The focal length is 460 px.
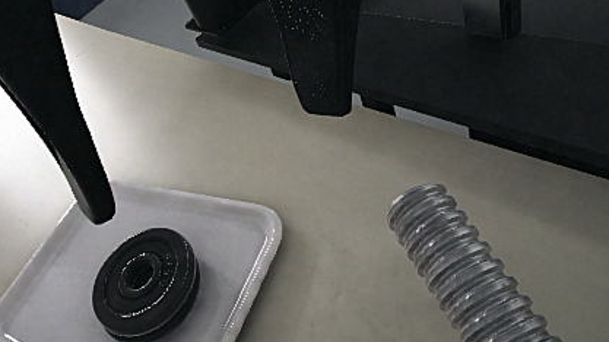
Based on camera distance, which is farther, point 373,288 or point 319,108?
point 373,288

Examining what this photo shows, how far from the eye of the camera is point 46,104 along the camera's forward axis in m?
0.097

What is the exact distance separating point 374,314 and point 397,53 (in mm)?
236

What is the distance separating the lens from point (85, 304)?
38.7 cm

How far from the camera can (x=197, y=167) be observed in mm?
469

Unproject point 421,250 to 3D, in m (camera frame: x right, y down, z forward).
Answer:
(0.038, 0.027, 0.166)

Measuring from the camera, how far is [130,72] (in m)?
0.666

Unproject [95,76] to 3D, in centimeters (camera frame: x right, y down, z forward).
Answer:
(-34.2, -15.5, 69.9)

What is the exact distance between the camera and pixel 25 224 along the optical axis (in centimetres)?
49.9

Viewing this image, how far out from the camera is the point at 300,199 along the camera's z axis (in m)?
0.399

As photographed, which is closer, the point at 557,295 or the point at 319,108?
the point at 319,108

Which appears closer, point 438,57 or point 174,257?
point 174,257

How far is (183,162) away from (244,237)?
0.463ft

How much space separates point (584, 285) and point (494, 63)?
0.175 meters

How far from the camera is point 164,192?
1.444 ft

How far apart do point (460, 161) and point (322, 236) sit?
0.391 ft

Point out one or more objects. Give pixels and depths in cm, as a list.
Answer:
- black weight plate (135, 310): 33.4 cm
- silver dumbbell bar (453, 260): 15.7 cm

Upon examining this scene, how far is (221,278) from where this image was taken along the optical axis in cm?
36.4
